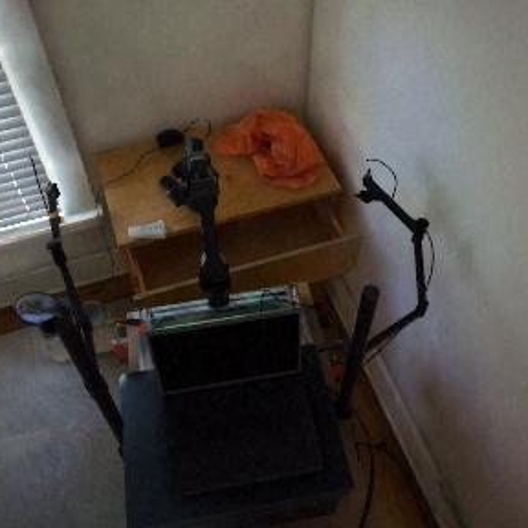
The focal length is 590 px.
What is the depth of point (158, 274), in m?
2.161
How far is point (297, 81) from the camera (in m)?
2.336
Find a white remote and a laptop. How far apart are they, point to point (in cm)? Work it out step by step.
White remote: pixel (138, 231), depth ≈ 196.9 cm
Laptop: pixel (244, 415), depth ≈ 142.2 cm
Offset across the image ≈ 60.0 cm
Depth offset = 196.9 - 142.2 = 54.7 cm
Total distance = sqrt(offset across the image^2 + depth offset^2) = sqrt(60.0^2 + 54.7^2) = 81.2 cm
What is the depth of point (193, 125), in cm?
232.3
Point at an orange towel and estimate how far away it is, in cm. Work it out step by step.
Pixel: (283, 138)
Opposite edges: (235, 124), (322, 173)
Span in pixels = sqrt((322 - 235)^2 + (173 - 124)^2) = 100 px
Actual span ≈ 37.8 cm
Distance from the camera = focal length * actual span / span in pixels = 590 * 37.8 / 100 = 223.0 cm
